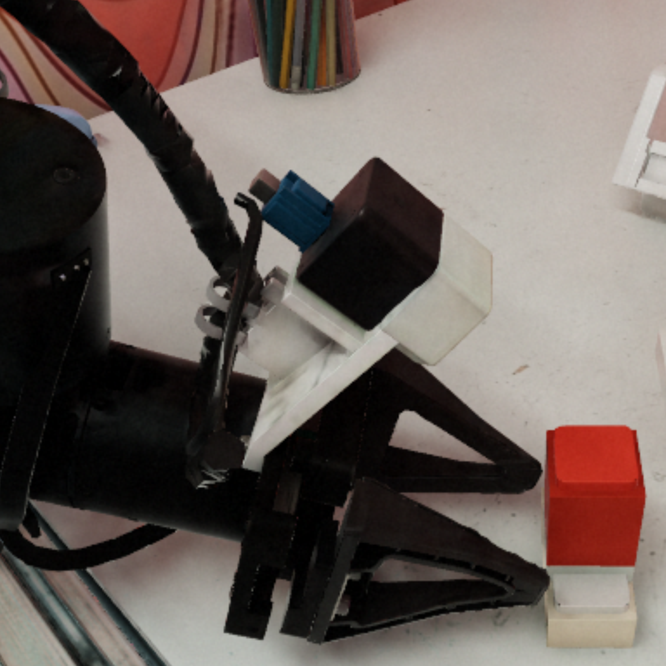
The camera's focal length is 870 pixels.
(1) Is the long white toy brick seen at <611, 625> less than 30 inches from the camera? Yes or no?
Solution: Yes.
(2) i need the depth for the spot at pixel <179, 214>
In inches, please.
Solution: Roughly 23.5 inches.
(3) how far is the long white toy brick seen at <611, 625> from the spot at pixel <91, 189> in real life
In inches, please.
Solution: Roughly 8.5 inches.
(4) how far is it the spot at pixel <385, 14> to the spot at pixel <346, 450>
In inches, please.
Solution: Roughly 26.4 inches.
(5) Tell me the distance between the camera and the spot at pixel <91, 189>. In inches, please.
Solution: Roughly 9.1 inches.
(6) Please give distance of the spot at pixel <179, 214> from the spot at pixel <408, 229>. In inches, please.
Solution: Roughly 15.4 inches.
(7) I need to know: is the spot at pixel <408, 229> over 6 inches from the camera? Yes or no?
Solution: Yes.
